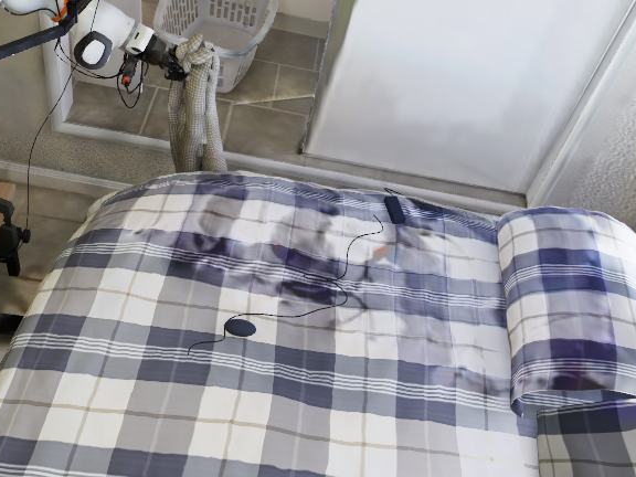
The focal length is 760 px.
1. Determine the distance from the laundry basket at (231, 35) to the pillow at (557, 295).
1.99 metres
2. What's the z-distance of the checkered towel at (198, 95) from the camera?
2.12 metres
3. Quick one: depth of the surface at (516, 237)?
2.16 metres
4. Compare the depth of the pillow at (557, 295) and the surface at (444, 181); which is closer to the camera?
the pillow at (557, 295)
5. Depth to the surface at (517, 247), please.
2.14 metres
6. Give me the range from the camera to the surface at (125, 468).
1.66 metres
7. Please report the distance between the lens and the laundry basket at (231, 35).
3.34 metres
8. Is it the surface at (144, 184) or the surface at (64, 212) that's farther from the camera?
the surface at (64, 212)
